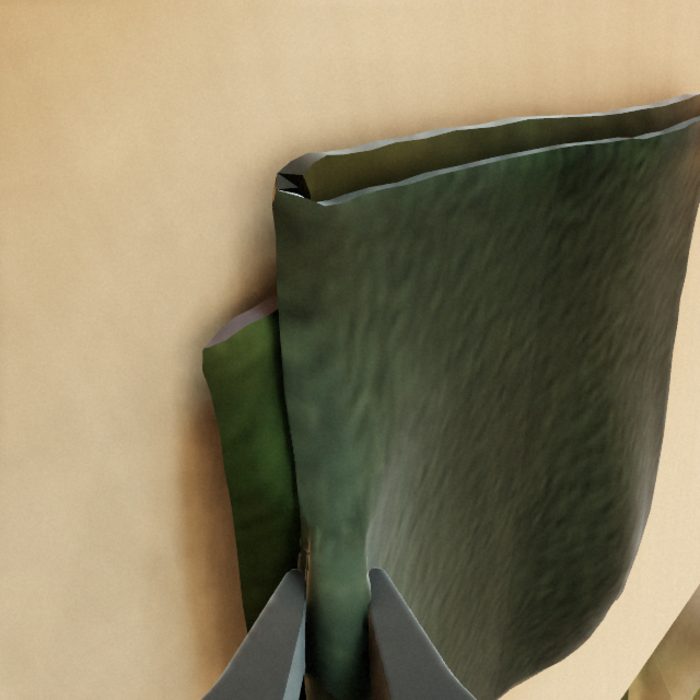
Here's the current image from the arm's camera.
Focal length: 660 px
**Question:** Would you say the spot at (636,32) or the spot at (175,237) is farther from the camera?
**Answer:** spot at (636,32)

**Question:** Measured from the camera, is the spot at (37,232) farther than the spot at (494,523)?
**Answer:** no

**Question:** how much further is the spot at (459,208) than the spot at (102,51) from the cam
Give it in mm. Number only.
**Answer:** 36

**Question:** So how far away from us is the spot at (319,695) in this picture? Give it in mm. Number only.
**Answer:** 88

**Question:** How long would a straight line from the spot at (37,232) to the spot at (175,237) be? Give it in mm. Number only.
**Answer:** 19

